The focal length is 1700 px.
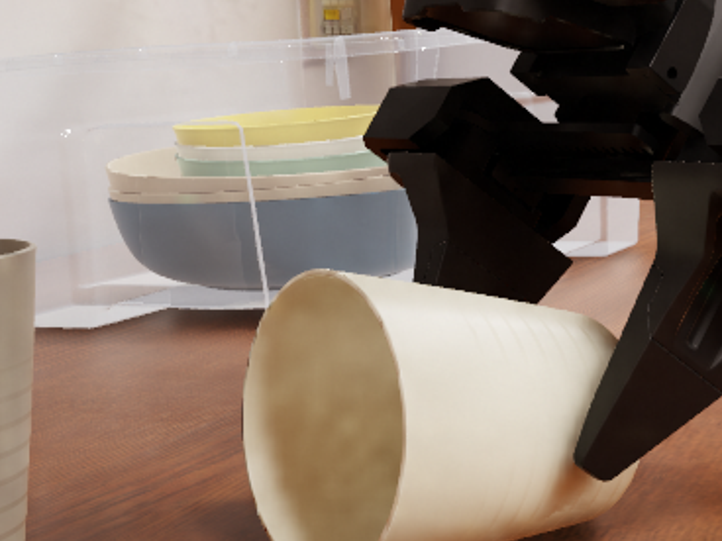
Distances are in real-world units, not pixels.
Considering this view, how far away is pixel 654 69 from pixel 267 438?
13.7 centimetres

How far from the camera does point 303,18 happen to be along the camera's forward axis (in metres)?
1.60

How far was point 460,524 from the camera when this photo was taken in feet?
1.32

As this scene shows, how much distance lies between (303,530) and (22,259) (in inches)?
3.96

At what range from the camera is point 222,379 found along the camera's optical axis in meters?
0.69

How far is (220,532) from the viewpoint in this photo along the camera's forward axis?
463 millimetres

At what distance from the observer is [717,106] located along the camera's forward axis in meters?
0.39

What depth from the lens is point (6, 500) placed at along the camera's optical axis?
408 mm

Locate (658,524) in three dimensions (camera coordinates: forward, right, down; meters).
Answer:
(0.446, 0.078, 0.066)

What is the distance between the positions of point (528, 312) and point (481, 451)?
4.8 cm

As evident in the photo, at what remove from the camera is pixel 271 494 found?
440mm

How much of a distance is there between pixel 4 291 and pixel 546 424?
133mm

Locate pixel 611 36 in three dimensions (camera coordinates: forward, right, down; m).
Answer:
(0.421, 0.061, -0.058)

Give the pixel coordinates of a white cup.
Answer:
(434, 469)

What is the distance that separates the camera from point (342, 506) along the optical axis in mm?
445
